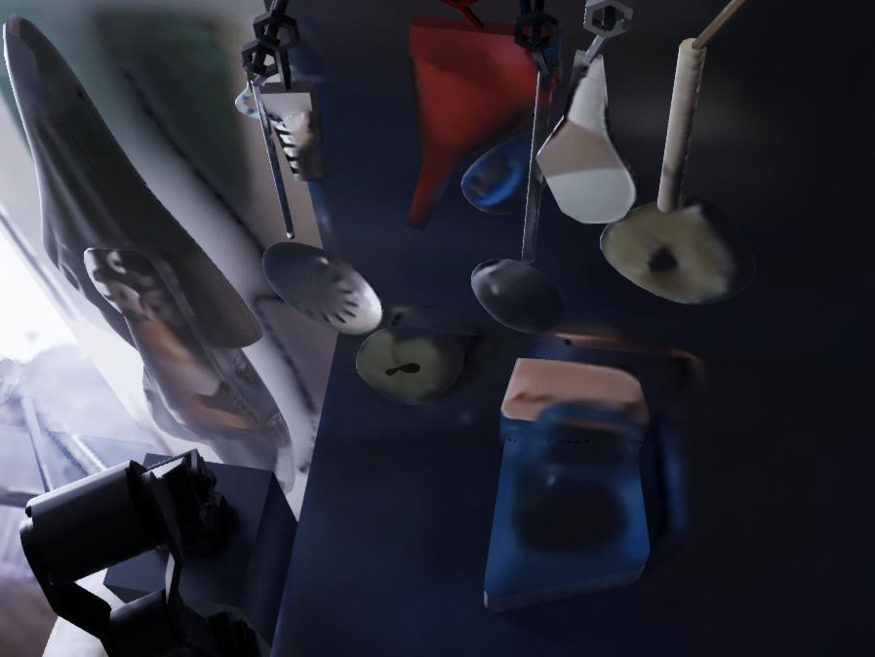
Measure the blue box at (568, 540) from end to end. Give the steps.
True size: about 15.7 cm
Opposite edges: (564, 598), (576, 433)
Size in pixels = sqrt((576 - 564)^2 + (598 - 433)^2) = 165 px
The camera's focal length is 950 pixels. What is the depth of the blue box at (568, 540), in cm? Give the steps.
Depth = focal length * true size / size in pixels = 950 * 15.7 / 165 = 90.4 cm
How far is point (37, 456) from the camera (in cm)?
188.2
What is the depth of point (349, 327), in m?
0.833
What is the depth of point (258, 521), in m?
0.962
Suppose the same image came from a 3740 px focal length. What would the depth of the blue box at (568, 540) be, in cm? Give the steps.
Depth = focal length * true size / size in pixels = 3740 * 15.7 / 165 = 355.9 cm
